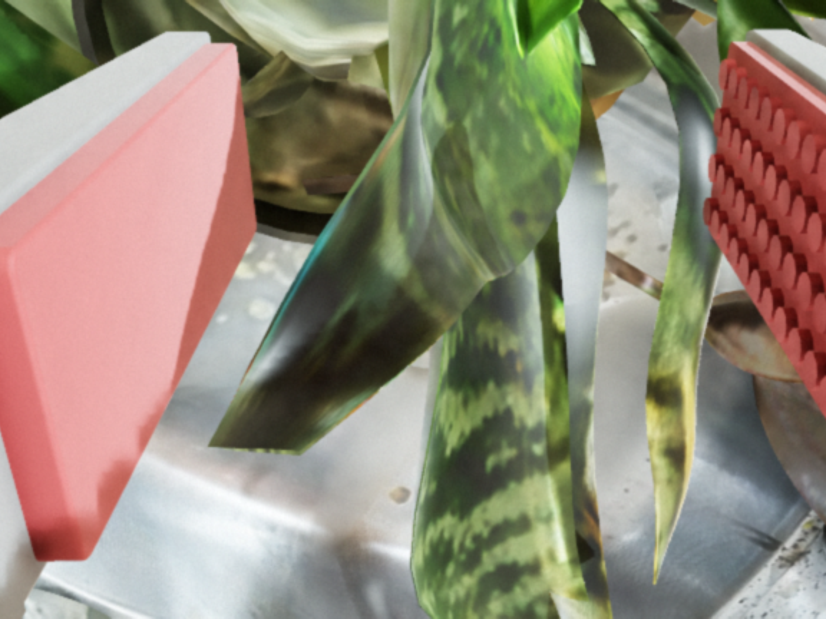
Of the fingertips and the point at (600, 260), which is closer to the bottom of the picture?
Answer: the point at (600, 260)
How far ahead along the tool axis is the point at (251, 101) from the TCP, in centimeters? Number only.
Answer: 14.5
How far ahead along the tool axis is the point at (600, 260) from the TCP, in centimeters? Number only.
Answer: 13.0
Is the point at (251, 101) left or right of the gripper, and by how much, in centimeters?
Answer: 5.7 to the left
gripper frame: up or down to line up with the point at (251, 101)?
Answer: down
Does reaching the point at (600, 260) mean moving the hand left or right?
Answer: right
